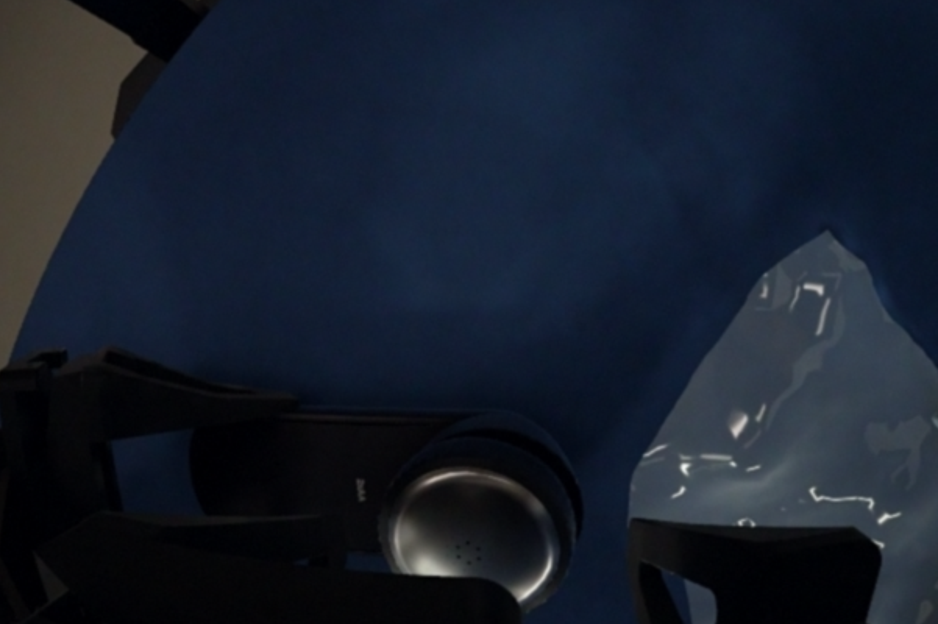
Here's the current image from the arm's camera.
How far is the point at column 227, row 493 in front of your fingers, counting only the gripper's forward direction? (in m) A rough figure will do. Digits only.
0.04
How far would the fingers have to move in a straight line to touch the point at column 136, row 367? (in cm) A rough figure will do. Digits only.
14
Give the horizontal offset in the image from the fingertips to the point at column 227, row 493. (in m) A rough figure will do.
0.10 to the left
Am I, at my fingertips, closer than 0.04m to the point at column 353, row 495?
no
